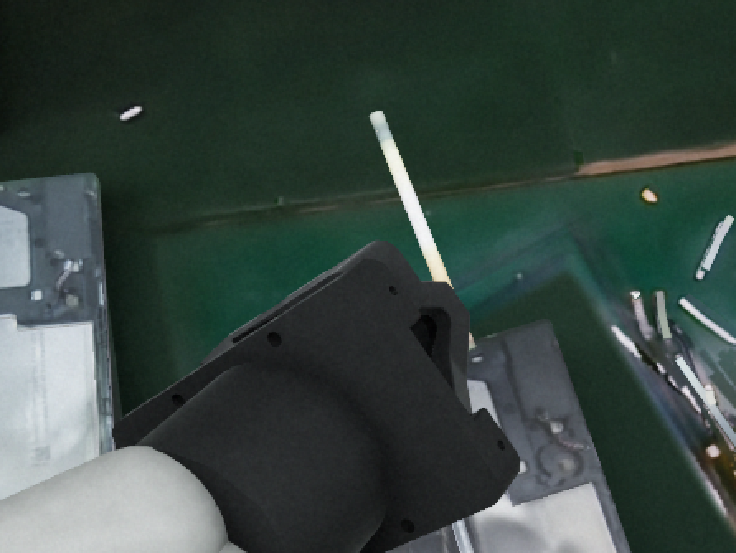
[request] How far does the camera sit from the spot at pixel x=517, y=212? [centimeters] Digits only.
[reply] 58.7
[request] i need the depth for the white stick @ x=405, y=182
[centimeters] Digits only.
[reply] 40.4
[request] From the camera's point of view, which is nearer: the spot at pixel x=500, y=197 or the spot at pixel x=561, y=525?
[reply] spot at pixel x=561, y=525
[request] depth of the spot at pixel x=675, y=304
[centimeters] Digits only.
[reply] 57.5
